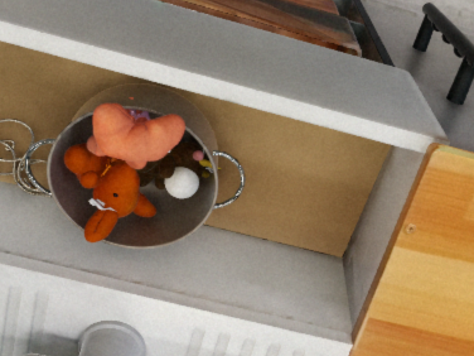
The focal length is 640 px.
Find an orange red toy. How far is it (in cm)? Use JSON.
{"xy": [110, 184], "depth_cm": 45.2}
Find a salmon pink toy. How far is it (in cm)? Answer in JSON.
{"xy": [144, 135], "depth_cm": 39.3}
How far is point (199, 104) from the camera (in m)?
0.48
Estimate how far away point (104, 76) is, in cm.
47.1
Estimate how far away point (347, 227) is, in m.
0.54
